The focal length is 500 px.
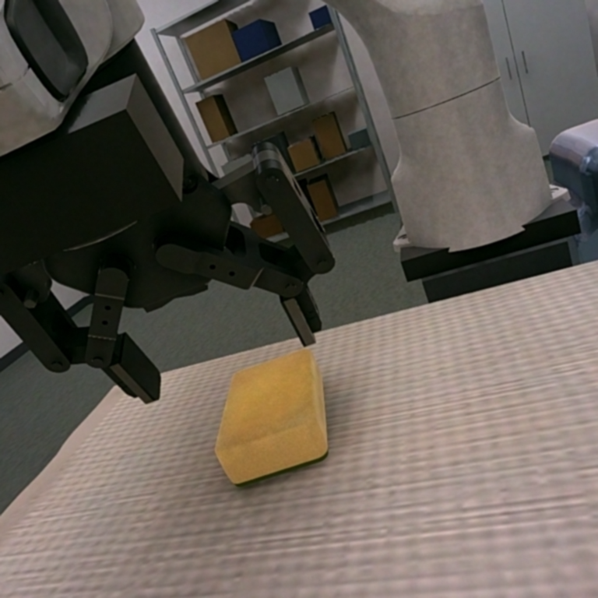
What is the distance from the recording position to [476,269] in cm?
50.3

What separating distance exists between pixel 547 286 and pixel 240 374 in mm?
259

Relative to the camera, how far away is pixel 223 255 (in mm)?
211

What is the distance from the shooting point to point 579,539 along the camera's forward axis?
0.21m

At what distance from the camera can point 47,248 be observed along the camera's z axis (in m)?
0.13

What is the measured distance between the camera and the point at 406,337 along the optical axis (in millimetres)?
420

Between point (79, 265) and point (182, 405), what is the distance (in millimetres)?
280

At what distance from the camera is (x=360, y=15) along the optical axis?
1.526ft

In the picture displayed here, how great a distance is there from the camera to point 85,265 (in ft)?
0.69

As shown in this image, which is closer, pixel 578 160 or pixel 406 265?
pixel 406 265

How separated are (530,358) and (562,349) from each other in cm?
2.1

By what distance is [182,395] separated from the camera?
0.48m

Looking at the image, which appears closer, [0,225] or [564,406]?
[0,225]

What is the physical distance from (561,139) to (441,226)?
1.177ft

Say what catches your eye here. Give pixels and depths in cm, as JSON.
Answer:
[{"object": "yellow sponge", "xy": [262, 442], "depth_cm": 30.8}]

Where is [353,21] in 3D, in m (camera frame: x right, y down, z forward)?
(0.053, -0.266, 0.481)

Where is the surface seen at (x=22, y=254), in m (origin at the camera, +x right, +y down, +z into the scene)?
(-0.070, -0.011, 0.127)

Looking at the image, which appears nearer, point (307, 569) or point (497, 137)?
point (307, 569)
